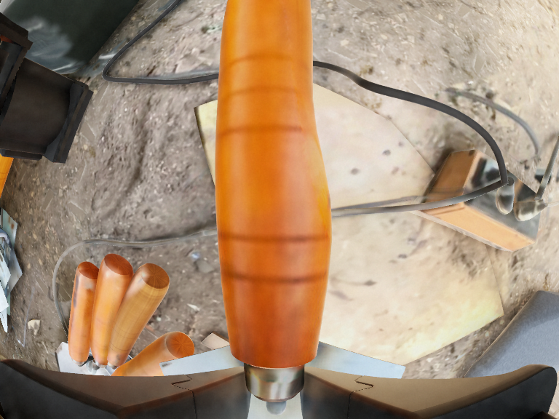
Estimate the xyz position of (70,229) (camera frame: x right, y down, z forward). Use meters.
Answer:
(-0.281, 0.027, 0.285)

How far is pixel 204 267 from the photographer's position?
0.917 feet

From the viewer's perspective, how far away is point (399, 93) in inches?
5.93

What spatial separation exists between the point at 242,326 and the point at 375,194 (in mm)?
223

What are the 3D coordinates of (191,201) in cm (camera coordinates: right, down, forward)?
(-9.4, -0.8, 27.8)

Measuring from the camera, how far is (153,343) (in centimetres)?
18.5

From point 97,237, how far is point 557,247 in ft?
2.165

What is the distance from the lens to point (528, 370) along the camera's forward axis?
0.021m

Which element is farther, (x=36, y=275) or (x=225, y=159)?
(x=36, y=275)

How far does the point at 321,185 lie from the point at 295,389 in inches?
2.26

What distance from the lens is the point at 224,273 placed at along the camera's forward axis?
2.59 inches

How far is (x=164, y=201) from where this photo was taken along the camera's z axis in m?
0.279

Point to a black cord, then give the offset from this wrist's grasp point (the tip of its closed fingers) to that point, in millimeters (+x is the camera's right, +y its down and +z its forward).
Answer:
[390,91], offset (71, -136, 67)

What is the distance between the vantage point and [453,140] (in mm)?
255

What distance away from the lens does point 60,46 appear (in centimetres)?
20.5

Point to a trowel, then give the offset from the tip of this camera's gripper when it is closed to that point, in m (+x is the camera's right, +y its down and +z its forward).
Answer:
(152, 285), offset (-0.100, 0.000, 0.106)

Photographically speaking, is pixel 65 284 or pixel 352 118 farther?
pixel 65 284

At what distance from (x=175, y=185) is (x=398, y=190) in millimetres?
235
